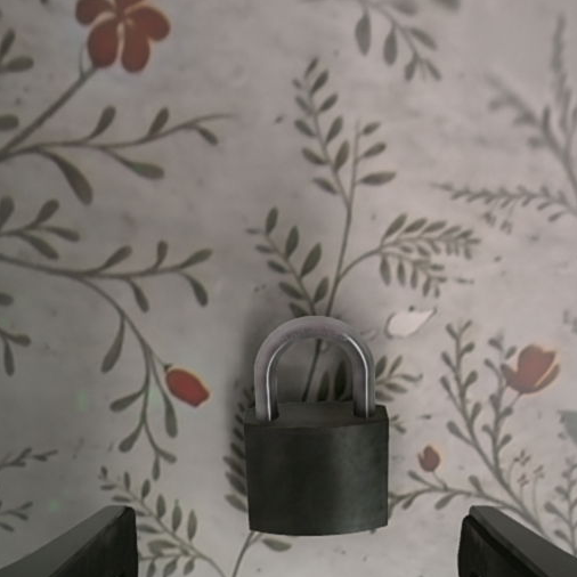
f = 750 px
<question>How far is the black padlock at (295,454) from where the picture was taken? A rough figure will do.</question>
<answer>16 centimetres</answer>
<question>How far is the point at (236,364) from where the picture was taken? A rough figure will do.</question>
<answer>17 centimetres</answer>
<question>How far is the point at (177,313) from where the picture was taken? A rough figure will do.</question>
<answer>17 centimetres</answer>
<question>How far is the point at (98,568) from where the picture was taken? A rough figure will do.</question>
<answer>12 centimetres</answer>
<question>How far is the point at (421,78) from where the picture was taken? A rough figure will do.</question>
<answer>15 centimetres</answer>
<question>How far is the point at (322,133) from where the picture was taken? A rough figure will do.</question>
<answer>16 centimetres</answer>
